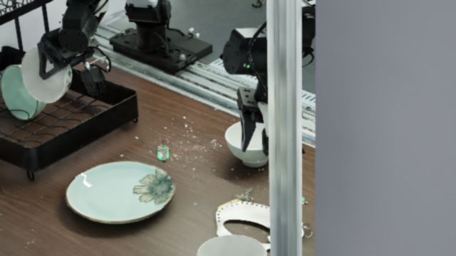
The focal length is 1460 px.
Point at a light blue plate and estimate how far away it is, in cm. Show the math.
Pixel: (105, 191)
Opposite edges: (65, 192), (175, 192)
Apparent size = 175 - 65 = 110 px
True size ≈ 20.0 cm
Depth = focal length · true size / apparent size = 1460 · 20.0 / 110 = 265.5 cm
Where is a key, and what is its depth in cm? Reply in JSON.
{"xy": [164, 149], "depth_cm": 279.8}
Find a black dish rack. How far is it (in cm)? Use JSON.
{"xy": [97, 128], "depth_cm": 279.0}
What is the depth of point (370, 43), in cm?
158.9
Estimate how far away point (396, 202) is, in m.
1.663
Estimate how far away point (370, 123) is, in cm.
163.9
